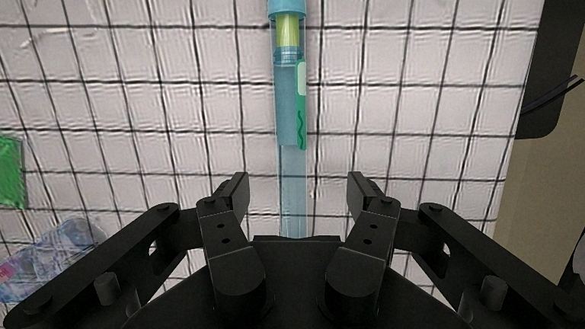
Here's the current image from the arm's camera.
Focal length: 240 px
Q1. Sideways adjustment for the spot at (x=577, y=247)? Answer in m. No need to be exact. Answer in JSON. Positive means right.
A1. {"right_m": 0.32}

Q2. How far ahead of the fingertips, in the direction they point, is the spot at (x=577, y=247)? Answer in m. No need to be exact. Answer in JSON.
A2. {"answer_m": 0.10}

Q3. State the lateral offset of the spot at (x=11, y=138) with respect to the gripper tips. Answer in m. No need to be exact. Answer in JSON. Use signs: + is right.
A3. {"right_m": -0.30}

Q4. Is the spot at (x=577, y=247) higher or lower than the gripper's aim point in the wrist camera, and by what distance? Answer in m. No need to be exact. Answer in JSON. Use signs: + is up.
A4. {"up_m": -0.11}

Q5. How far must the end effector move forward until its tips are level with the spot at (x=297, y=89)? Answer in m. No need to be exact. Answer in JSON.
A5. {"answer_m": 0.08}

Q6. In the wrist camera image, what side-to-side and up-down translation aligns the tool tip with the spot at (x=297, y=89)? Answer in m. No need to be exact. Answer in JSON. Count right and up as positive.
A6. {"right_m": 0.00, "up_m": 0.06}

